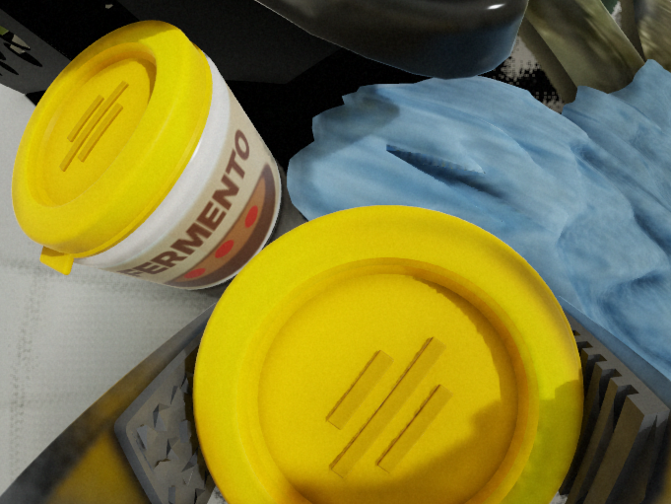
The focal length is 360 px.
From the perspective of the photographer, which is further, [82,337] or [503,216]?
[82,337]

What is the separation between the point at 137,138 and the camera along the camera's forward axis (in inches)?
2.19

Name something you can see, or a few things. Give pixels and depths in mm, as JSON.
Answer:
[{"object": "jar", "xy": [220, 203], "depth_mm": 79}]

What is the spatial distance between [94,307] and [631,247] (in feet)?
0.58

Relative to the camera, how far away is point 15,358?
125 millimetres

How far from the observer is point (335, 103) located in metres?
0.12

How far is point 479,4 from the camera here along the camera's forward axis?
0.174 feet

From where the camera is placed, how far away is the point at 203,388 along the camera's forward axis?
0.143 ft

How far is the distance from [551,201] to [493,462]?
5.9 centimetres

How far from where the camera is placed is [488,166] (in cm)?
8.0

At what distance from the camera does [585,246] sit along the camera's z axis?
7.2 cm

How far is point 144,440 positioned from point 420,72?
0.08 metres

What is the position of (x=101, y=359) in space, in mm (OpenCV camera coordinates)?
(-90, 37, 115)

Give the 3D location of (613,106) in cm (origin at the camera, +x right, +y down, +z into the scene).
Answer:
(8.9, -5.3, 9.0)

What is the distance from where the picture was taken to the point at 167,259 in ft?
0.26

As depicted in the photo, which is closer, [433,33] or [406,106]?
[433,33]

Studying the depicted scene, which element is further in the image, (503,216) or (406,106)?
(406,106)

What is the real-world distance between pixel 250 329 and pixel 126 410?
0.02 m
